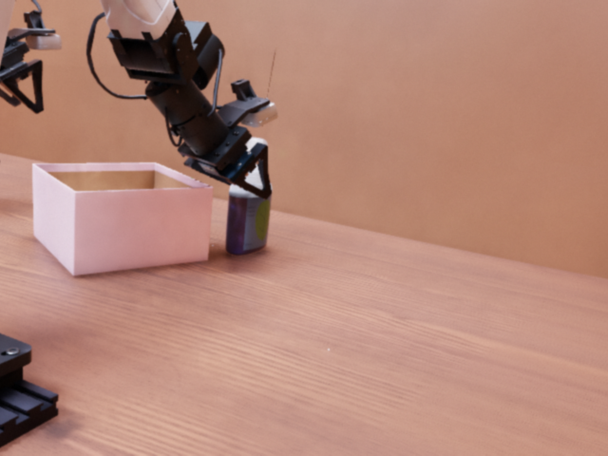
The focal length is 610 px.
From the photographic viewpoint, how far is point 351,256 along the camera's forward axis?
36.64 inches

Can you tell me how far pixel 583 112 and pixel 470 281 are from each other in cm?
32.3

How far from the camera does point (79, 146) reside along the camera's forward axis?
1.374 meters

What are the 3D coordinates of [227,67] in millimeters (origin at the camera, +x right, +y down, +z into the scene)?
(-149, -312, 1183)

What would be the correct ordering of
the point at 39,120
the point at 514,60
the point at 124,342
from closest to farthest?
the point at 124,342
the point at 514,60
the point at 39,120

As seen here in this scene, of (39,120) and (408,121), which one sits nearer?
(408,121)

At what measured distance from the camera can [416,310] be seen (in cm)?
73.5

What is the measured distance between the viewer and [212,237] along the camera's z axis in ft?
3.125

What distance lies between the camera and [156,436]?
434 millimetres

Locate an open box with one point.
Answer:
(145, 201)

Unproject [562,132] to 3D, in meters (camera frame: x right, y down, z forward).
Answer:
(0.402, -0.148, 0.948)

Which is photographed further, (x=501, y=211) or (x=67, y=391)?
(x=501, y=211)

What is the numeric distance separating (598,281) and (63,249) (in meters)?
0.775

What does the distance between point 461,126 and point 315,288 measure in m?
0.418

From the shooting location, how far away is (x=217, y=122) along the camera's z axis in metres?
0.781

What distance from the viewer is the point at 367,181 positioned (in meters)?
1.089

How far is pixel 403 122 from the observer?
104.7cm

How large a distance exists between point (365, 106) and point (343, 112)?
42 mm
